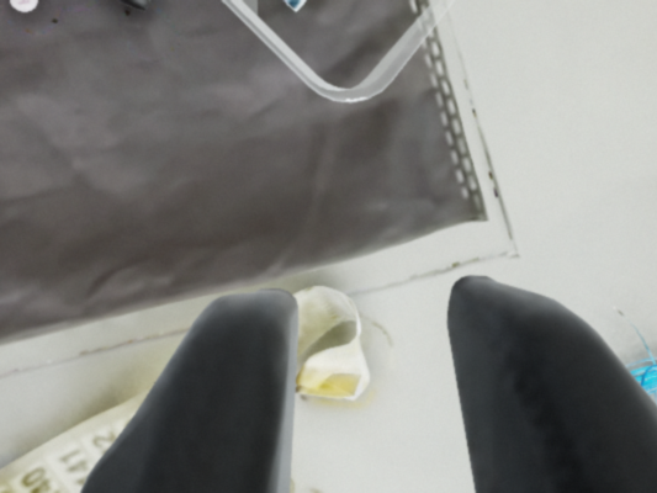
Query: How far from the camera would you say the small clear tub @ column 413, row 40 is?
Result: 20.9 cm
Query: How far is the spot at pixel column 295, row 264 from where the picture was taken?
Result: 21.3 cm
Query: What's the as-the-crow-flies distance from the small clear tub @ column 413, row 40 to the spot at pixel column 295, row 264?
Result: 6.5 cm
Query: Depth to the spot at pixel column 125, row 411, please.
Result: 21.1 cm
